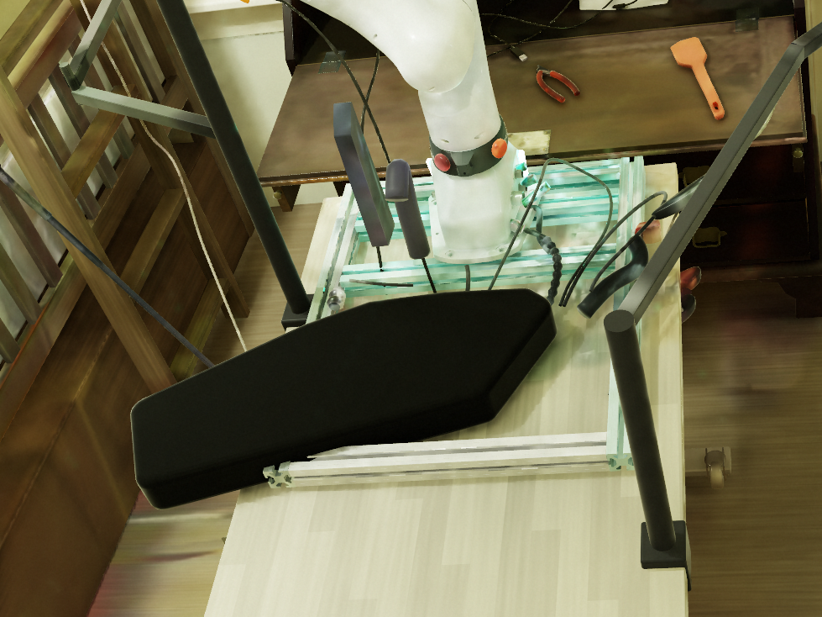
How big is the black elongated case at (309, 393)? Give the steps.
True span: about 61.4 cm
Edge pixels: (132, 442), (556, 327)
Span in pixels = sqrt((556 - 132)^2 + (442 - 327)^2) = 439 px
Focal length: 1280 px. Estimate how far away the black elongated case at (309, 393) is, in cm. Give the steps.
Depth = focal length * true span / span in pixels = 1280 * 61.4 / 439 = 179.0 cm
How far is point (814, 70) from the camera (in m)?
3.069
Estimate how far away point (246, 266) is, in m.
3.362
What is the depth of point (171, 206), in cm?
289.4
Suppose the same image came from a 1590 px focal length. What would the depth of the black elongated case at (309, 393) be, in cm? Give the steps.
Depth = focal length * true span / span in pixels = 1590 * 61.4 / 439 = 222.4 cm
